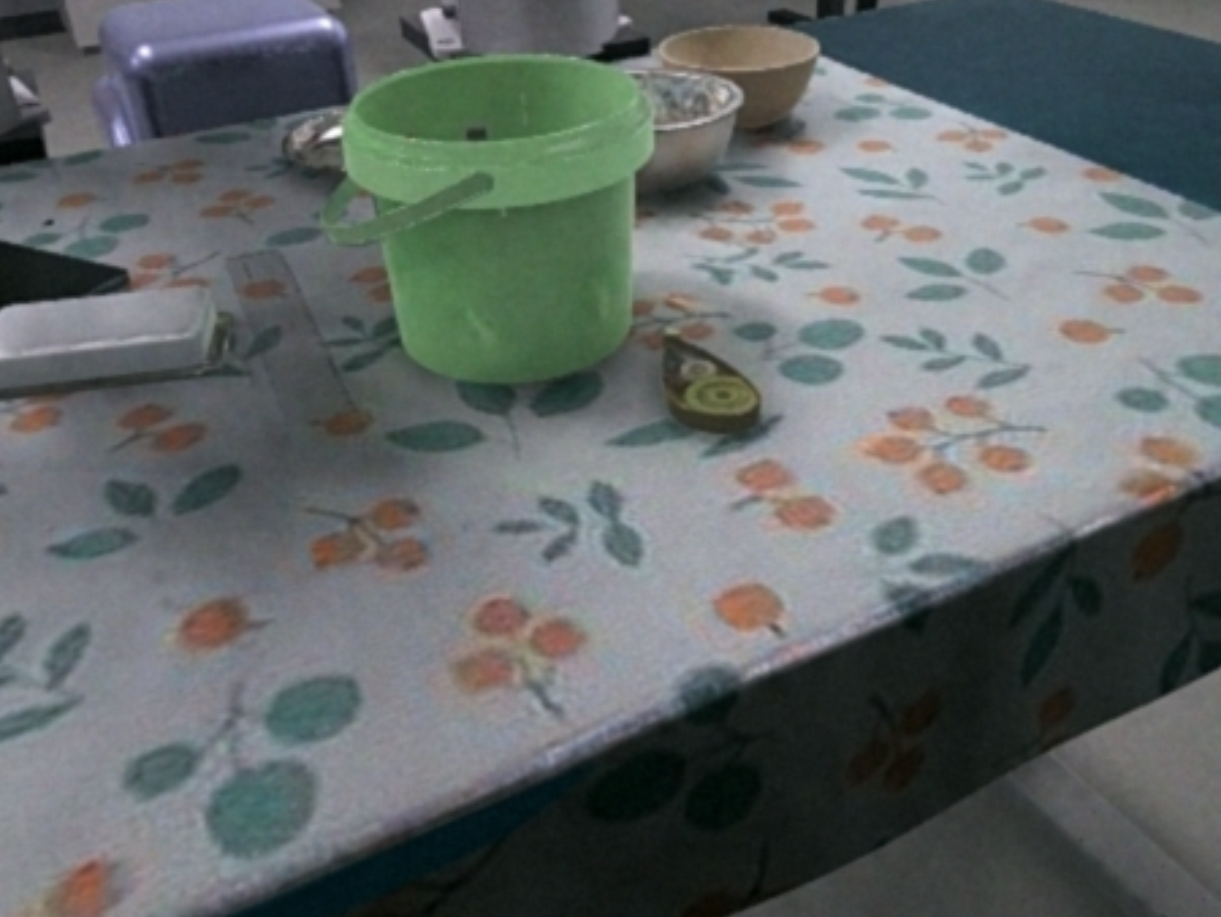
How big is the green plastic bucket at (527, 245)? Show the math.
Actual span ~ 15.2 cm
Edges: (331, 195), (632, 233)
Span in pixels = sqrt((632 - 331)**2 + (233 - 195)**2) = 303 px
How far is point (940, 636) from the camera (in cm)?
42.8
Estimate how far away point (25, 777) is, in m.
0.362
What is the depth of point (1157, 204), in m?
0.712
